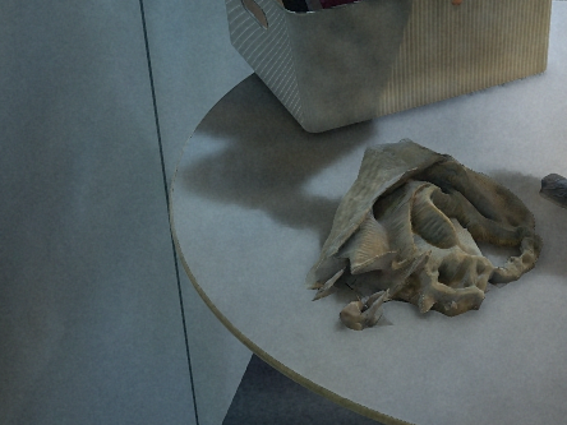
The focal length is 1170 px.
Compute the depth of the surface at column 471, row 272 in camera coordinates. It's 1.18 meters away.
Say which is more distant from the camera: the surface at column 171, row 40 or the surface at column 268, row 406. The surface at column 268, row 406 is the more distant one.
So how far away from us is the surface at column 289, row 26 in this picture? Roughly 1.39 meters from the viewpoint.
